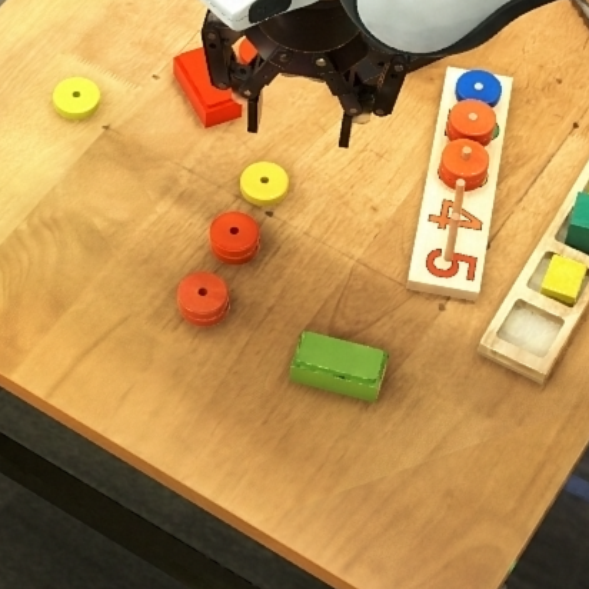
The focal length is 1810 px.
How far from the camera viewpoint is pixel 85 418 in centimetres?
126.9

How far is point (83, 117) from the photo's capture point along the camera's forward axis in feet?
4.654

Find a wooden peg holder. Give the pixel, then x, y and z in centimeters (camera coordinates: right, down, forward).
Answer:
[445, 268], at (11.2, -2.0, 133.9)

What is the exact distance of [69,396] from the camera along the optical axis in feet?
4.194

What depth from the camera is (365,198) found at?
1.389 metres

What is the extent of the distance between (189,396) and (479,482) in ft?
0.696

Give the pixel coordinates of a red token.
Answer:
(228,233)

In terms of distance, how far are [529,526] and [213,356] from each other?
25.5cm

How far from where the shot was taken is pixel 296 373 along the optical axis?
1.283 metres

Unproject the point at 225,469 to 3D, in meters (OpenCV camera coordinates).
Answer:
(-0.048, 0.121, 1.251)

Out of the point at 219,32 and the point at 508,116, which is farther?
the point at 508,116

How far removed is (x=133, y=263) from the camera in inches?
52.96

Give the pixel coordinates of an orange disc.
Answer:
(448,162)

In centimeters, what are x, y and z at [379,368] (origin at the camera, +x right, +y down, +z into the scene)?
(6.0, 5.2, 127.4)

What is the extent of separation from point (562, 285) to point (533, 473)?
151mm

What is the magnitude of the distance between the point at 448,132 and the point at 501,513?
321mm

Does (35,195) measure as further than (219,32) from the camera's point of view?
Yes

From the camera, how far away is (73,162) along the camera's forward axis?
1.397m

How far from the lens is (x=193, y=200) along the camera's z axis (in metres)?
1.381

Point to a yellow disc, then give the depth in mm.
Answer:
(80, 100), 1418 mm

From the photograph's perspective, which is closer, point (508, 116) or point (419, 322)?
point (419, 322)

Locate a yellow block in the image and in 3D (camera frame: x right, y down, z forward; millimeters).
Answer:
(563, 273), at (198, -15, 1332)
